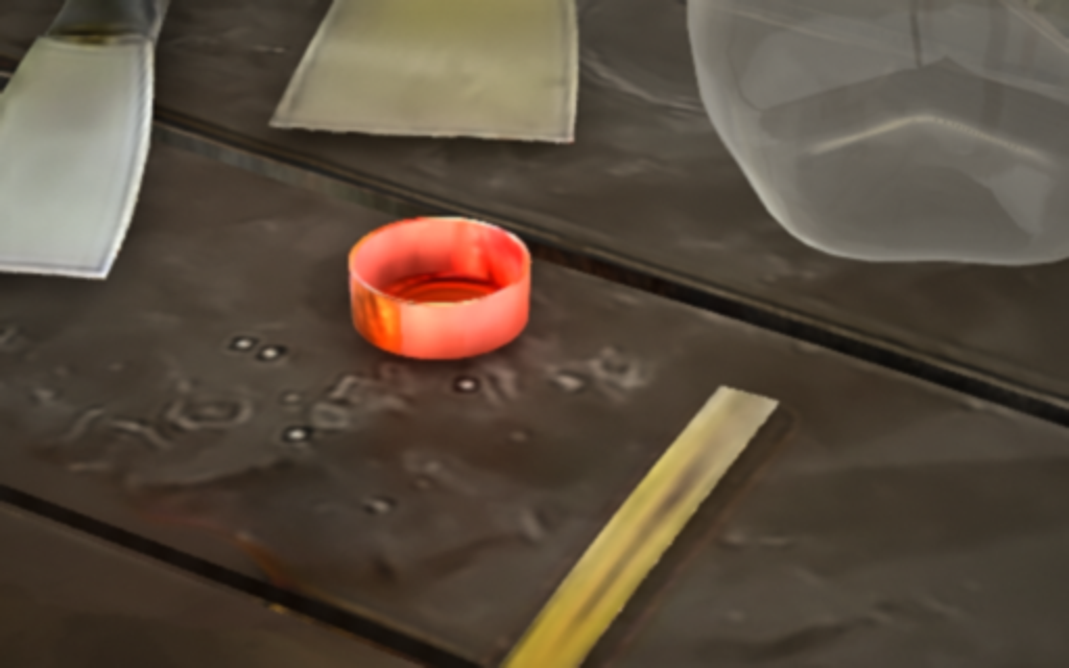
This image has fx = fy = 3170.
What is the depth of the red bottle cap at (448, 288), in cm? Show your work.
Actual size ≈ 3.0 cm
Endpoints: (350, 288), (529, 288)
Size in the image = 529 − 350 = 179 px
Depth = focal length × actual size / size in the image = 3170 × 3.0 / 179 = 53.1 cm
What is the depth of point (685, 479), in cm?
49.0
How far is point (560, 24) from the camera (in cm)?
61.0
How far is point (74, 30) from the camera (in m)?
0.606
